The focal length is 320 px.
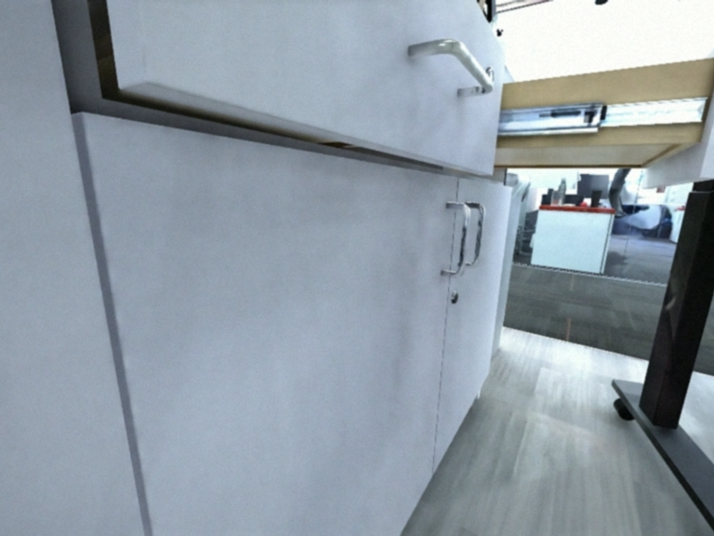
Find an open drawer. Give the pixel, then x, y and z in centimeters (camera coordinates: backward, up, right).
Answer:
(610, 123), at (-37.8, 18.6, 32.7)

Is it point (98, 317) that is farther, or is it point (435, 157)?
point (435, 157)

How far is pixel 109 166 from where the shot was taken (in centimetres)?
14.5

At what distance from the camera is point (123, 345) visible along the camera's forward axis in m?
0.160

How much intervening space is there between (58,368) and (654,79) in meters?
0.585

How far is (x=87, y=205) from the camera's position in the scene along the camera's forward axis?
15.0cm

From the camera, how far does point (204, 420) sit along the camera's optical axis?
0.199m

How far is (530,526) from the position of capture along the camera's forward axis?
0.596 meters

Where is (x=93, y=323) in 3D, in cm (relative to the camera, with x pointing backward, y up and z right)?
(-15.0, -2.4, -11.1)

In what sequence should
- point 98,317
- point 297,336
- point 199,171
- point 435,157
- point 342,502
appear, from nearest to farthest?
point 98,317 < point 199,171 < point 297,336 < point 435,157 < point 342,502

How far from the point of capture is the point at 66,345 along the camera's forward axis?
14.4 centimetres

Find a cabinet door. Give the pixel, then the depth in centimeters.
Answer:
(489, 236), 69.8 centimeters

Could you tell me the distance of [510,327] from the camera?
151.0 cm

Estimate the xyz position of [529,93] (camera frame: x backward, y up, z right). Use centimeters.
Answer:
(-43.0, 24.7, 24.7)

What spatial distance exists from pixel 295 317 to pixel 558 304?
6.693ft

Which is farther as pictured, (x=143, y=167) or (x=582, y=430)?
(x=582, y=430)

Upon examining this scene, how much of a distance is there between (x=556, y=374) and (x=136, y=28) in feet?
4.471

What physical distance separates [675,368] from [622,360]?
25.01 inches

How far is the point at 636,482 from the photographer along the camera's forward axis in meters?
0.672
